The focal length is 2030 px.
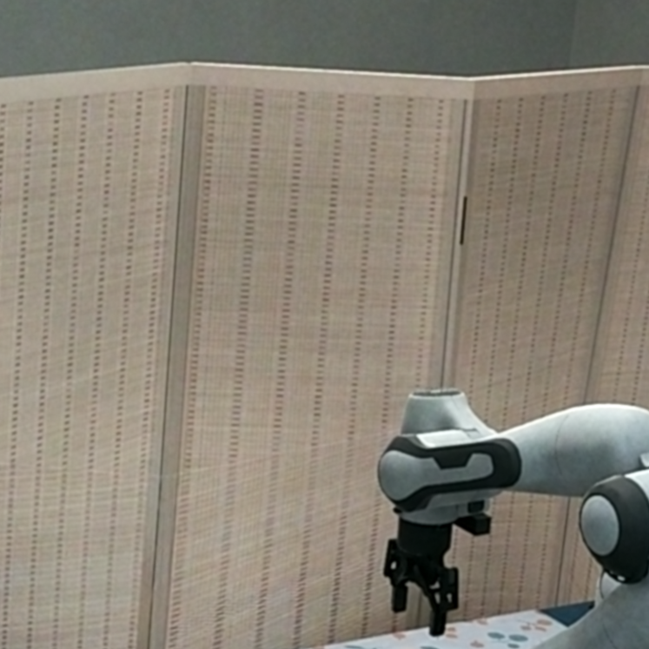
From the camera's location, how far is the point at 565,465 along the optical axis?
7.885 ft

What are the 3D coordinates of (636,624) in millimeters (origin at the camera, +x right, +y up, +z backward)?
(357, -343, -2314)

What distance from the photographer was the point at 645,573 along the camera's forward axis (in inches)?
89.85

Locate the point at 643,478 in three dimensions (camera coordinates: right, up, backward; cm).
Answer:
(36.0, -17.4, -229.0)

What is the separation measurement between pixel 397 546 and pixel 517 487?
0.397 m

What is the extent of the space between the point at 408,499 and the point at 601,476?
308 millimetres

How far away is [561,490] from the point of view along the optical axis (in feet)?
8.001

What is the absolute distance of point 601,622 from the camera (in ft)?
7.753

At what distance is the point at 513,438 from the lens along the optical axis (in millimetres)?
2460

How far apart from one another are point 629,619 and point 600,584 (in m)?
0.690

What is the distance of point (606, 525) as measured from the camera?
2258 mm

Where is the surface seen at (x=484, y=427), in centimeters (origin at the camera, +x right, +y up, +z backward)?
(21.0, -13.6, -266.1)

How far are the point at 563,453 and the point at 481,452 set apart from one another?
118 mm

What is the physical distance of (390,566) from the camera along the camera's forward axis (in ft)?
9.285

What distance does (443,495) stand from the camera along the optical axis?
8.510 feet

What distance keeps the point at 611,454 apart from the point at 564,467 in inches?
3.15

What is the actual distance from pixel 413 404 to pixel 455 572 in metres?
0.236

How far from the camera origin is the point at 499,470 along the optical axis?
2458 mm
